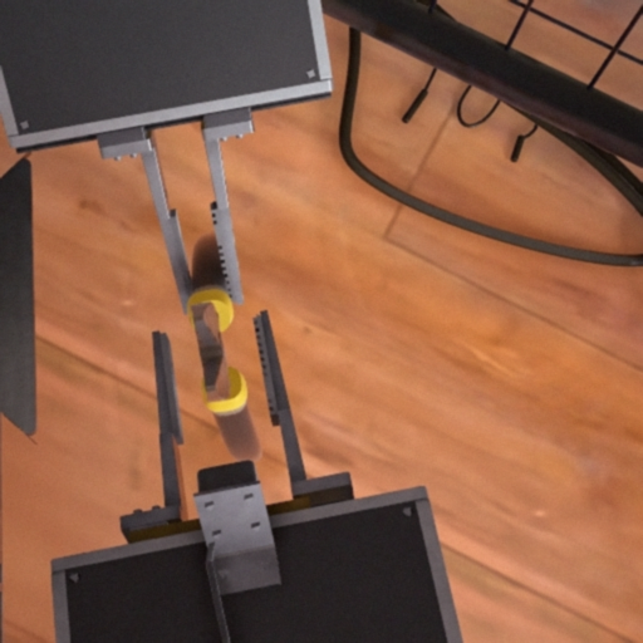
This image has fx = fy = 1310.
closer one? the surface at (11, 302) / the black cable at (351, 156) Answer: The surface at (11, 302)
From the camera, how far is the black wire grid rack at (507, 79)? Give it in inches. Answer: Roughly 39.6 in
In the actual world, the black wire grid rack at (507, 79) is how far from the black cable at (351, 156)? Give it in inches. Answer: Roughly 5.6 in
What's the z-distance of the surface at (320, 29) from the camera? Give it in inches. Answer: Roughly 24.8 in
How far away from the viewer does the surface at (108, 13) sit? Give it in inches. Answer: Roughly 24.3 in
Checking: how far is the surface at (607, 258) from my camera right now? Give it in inches. Answer: Roughly 42.2 in
